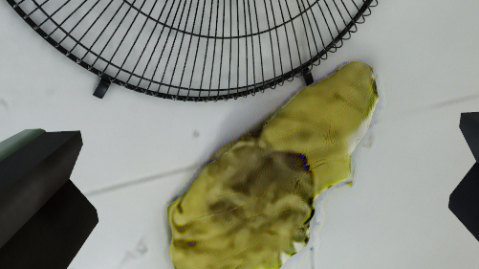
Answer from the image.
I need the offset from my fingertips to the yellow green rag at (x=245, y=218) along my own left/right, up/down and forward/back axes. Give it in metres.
0.013 left, 0.218 down, 0.353 forward
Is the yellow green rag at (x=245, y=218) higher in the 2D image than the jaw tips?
no
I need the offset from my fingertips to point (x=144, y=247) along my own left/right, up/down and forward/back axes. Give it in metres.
0.131 left, 0.246 down, 0.332 forward
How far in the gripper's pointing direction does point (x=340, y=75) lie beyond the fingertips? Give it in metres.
0.382
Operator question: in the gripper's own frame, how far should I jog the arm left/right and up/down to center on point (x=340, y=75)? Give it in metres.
0.094 right, 0.051 down
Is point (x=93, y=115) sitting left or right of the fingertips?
left
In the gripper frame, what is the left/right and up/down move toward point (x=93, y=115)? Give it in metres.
0.161 left, 0.078 down
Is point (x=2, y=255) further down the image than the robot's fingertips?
yes
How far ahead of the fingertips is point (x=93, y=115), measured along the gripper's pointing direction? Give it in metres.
0.306
